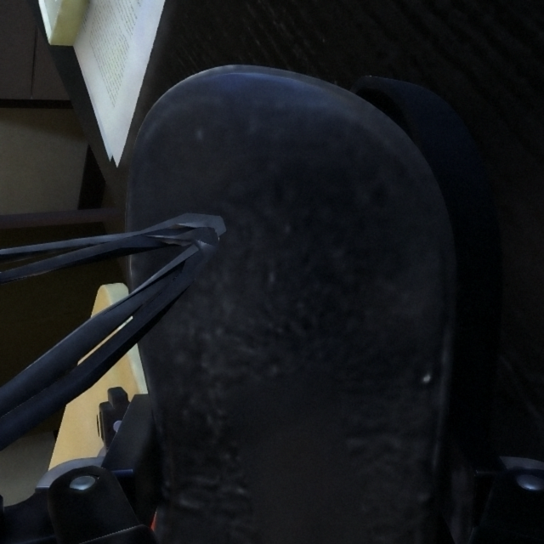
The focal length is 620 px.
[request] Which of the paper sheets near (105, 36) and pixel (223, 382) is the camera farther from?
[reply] the paper sheets near (105, 36)
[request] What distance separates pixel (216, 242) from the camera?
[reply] 78 mm
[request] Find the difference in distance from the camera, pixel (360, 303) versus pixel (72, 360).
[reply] 59 mm
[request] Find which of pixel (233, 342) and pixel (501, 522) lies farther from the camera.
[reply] pixel (233, 342)
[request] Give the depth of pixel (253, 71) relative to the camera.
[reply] 123 mm
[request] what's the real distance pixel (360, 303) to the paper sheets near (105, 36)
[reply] 426 mm
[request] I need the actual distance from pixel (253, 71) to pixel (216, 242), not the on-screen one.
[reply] 57 mm
